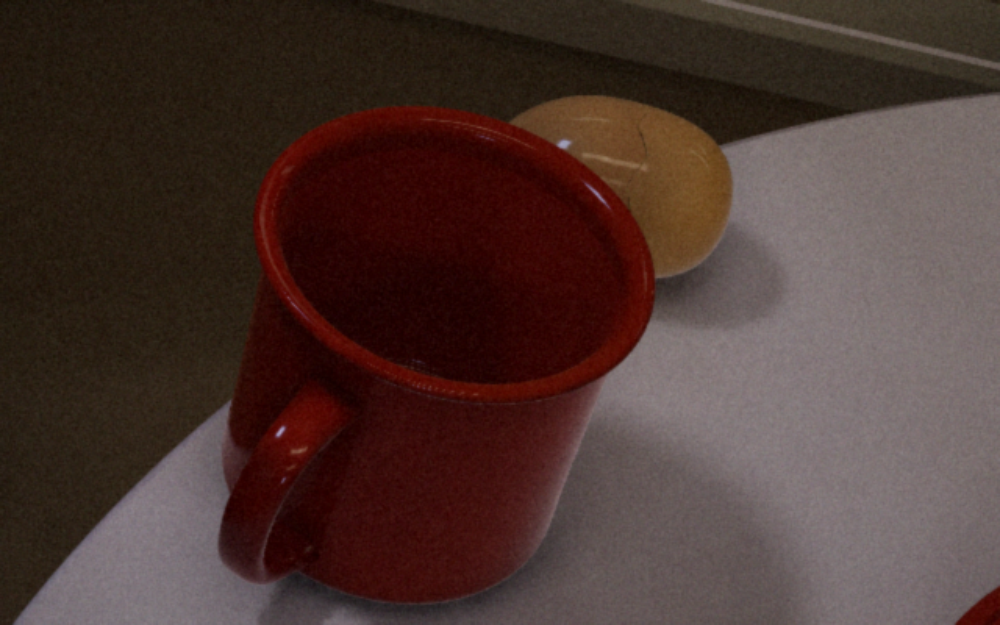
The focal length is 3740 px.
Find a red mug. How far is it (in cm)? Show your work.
Position in the image: (461, 419)
Edge pixels: (406, 604), (473, 112)
Size in the image = √((473 − 406)² + (604 − 112)²) = 497 px
True size ≈ 11.4 cm
Distance from the camera = focal length × true size ÷ size in the image = 3740 × 11.4 ÷ 497 = 85.8 cm
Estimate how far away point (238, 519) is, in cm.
81.3
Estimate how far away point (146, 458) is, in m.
1.876
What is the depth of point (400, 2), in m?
2.158
